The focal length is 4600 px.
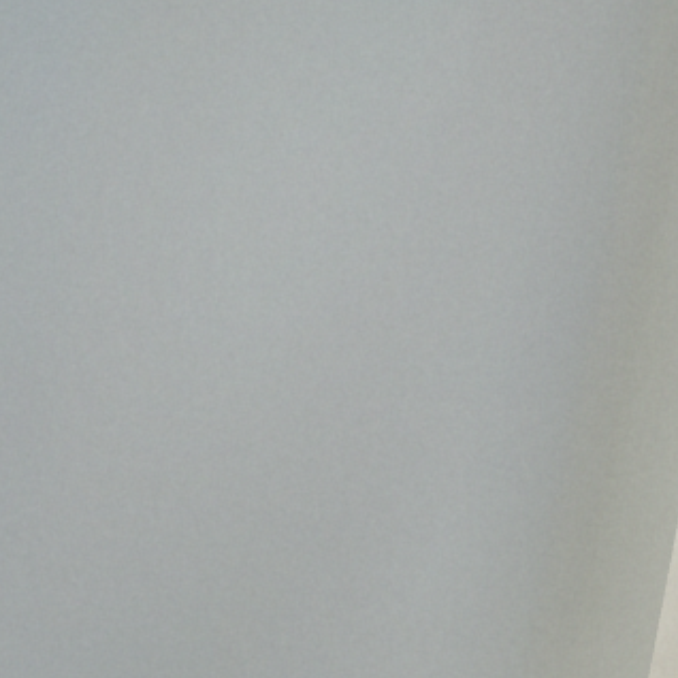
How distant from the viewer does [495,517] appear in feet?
1.984

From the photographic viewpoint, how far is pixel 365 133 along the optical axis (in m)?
0.526

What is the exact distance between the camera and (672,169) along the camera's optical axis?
61.4 cm

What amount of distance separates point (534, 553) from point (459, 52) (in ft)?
0.340

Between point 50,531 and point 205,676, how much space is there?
0.179 ft

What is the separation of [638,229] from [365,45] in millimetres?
102

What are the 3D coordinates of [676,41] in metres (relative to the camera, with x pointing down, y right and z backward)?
(-0.039, 0.044, -0.598)

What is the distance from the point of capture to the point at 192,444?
0.517 m

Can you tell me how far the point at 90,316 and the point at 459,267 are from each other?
0.090 metres

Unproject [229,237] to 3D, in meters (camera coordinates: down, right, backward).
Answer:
(-0.011, -0.012, -0.506)

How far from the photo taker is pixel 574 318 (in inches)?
23.74

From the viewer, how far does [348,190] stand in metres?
0.528

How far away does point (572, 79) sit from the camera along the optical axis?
22.54 inches

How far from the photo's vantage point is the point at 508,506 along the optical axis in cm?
60.7

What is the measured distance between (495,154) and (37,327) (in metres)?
0.101

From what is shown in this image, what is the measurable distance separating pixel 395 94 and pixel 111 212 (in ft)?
0.196

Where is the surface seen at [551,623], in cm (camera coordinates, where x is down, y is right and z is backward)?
(3.9, 2.9, -63.8)

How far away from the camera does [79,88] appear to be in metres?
0.464
